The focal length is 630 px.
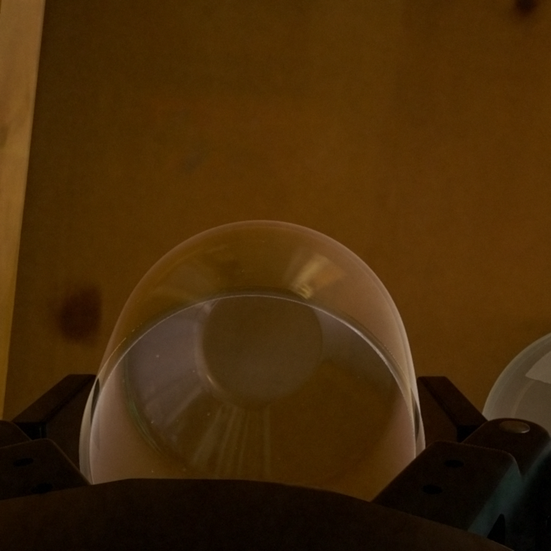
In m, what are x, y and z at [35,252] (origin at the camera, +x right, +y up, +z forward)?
(-0.107, 0.010, 0.283)

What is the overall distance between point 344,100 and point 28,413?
0.203 m

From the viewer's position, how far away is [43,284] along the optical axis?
28.4cm

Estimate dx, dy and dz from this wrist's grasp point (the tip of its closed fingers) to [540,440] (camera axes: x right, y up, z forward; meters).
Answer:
(0.047, 0.006, -0.060)

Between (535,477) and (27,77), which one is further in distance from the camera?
(27,77)

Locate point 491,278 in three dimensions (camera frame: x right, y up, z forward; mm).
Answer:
(97, -1, 287)

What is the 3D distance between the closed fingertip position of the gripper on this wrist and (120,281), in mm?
142

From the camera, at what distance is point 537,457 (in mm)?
98

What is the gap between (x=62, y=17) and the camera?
273 millimetres

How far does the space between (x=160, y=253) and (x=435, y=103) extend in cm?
13.8

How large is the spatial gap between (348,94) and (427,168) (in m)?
0.048

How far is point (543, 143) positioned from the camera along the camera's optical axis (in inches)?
11.07

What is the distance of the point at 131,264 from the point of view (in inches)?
11.18

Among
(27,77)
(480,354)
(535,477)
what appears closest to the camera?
(535,477)

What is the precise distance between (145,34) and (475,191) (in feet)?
0.526

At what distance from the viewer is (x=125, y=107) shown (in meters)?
0.277

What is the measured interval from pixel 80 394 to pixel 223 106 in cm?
17.3

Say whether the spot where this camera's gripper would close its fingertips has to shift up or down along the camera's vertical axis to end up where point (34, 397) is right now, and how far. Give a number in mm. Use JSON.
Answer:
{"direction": "down", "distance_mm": 23}

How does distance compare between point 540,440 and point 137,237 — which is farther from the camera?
point 137,237

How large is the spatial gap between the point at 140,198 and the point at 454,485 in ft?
0.749

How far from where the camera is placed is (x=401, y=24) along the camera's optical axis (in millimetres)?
275

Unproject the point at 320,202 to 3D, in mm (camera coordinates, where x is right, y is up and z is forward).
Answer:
(20, 32, 282)

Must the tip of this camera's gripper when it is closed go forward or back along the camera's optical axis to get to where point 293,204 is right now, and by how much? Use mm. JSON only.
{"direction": "forward", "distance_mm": 120}

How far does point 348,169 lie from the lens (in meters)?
0.281

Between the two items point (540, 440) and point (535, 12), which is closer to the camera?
point (540, 440)

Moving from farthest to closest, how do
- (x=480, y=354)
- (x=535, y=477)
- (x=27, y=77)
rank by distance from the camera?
(x=480, y=354) → (x=27, y=77) → (x=535, y=477)

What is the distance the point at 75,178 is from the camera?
0.280 meters
